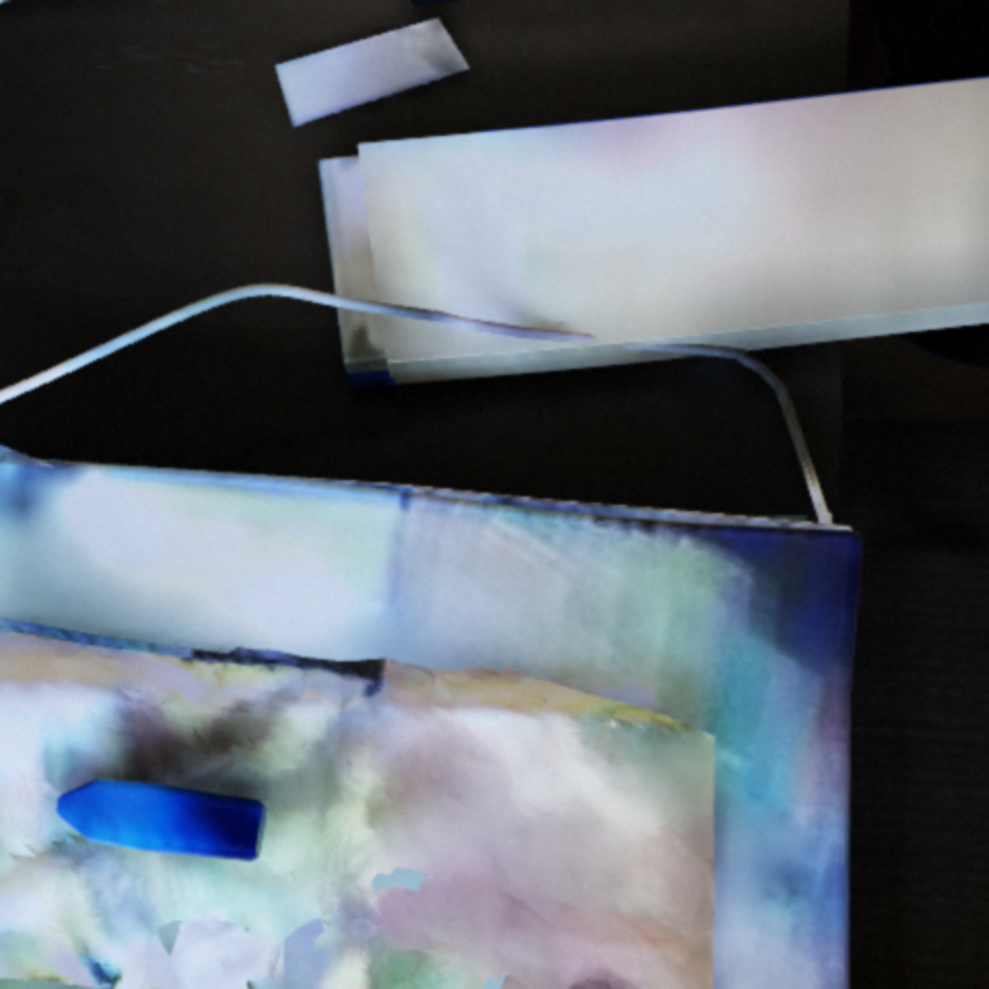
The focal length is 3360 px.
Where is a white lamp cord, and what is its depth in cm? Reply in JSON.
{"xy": [60, 369], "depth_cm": 110.7}
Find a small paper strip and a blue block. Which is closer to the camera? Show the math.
Small paper strip: at (384, 66), depth ≈ 121.0 cm
Blue block: at (137, 808), depth ≈ 104.7 cm
Depths: 104.7 < 121.0
Closer: blue block
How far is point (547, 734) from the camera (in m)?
1.055
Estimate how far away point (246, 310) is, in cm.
118.5
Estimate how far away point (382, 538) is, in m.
1.100
